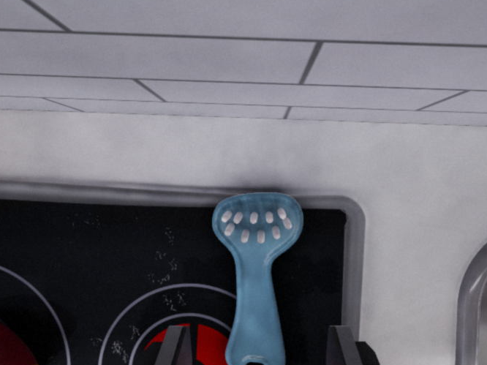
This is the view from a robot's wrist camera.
> does the blue brush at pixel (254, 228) fall within 9 cm of gripper tips
(A) Yes
(B) No
A
> How far is it, along the gripper's heading, from the fingertips to the spot at pixel (296, 214)?
(A) 3 cm
(B) 6 cm
B
> Say how the jaws should travel, in their own frame, to arrive at the spot at pixel (246, 166).
(A) left: 1 cm, then up: 5 cm, then forward: 7 cm
(B) left: 1 cm, then down: 5 cm, then forward: 7 cm
A
> Is the spot at pixel (4, 252) less than 30 cm from the gripper's fingertips?
(A) Yes
(B) No
A
> As seen by the hand camera, should the hand move up or down to line up on the spot at pixel (296, 214)?
(A) down
(B) up
B
> Give me the side offset to the spot at pixel (296, 214), measured from the fingertips. No need to be exact.
right: 2 cm
